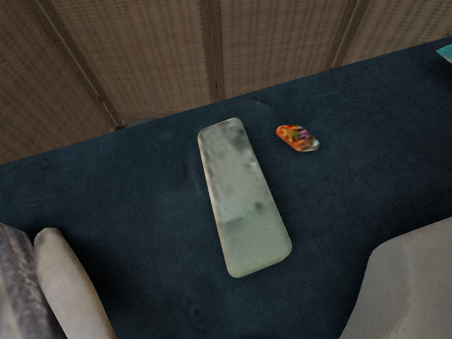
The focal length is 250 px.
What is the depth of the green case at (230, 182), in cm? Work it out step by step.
Real span ≈ 10.3 cm
Edges: (208, 126), (264, 268)
Span in pixels = √((264 - 208)² + (268 - 126)²) = 153 px
Depth = focal length · real span / span in pixels = 250 · 10.3 / 153 = 16.8 cm
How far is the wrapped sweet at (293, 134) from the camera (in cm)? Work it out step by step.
Real span ≈ 3.2 cm
Edges: (283, 126), (313, 150)
Span in pixels = √((313 - 283)² + (150 - 126)²) = 38 px
Depth = focal length · real span / span in pixels = 250 · 3.2 / 38 = 21.1 cm
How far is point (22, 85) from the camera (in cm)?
71.8
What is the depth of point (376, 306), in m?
0.105
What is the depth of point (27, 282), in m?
0.144
